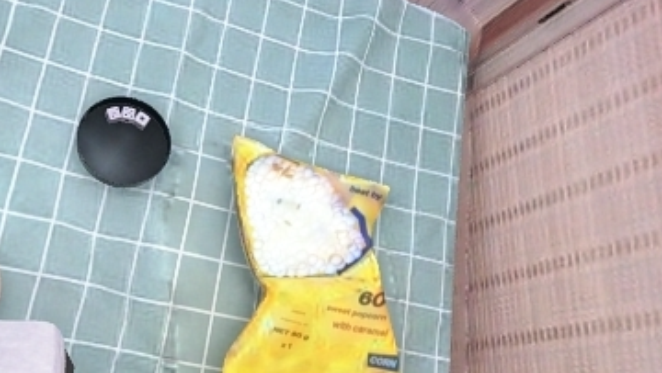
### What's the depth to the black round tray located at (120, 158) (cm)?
70.0

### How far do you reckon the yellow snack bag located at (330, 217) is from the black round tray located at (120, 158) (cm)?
19.7

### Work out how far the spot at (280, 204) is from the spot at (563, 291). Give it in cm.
29.0

